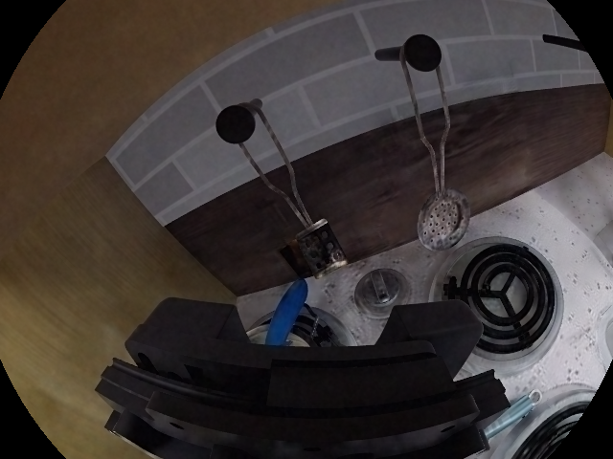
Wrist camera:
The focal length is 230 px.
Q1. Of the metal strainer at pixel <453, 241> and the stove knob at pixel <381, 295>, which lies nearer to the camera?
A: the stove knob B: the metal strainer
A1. B

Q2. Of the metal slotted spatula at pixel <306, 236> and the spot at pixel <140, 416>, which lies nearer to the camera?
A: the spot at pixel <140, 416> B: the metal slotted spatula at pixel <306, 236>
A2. A

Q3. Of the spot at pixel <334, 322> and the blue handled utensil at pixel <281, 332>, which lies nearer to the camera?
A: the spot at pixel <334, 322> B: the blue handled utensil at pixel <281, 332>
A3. B

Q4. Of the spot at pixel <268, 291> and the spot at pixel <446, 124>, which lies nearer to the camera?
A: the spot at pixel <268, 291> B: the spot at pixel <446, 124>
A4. B

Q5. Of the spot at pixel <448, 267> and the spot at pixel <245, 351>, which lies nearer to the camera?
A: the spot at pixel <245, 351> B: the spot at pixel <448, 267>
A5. A

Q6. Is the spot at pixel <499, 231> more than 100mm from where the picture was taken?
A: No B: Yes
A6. B

